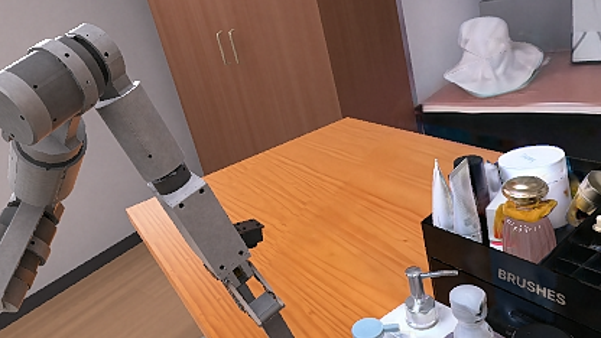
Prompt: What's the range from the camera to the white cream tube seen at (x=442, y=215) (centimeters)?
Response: 65.1 cm.

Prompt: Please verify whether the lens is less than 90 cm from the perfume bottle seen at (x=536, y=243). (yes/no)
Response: Yes.

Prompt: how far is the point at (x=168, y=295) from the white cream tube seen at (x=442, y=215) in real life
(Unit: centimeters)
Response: 204.9 cm.

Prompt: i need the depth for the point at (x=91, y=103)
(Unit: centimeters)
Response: 42.6 cm.

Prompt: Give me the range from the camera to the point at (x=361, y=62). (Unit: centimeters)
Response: 203.7 cm.

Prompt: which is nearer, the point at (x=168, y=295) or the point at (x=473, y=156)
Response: The point at (x=473, y=156).

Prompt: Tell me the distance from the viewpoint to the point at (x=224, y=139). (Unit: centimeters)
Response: 250.4 cm.

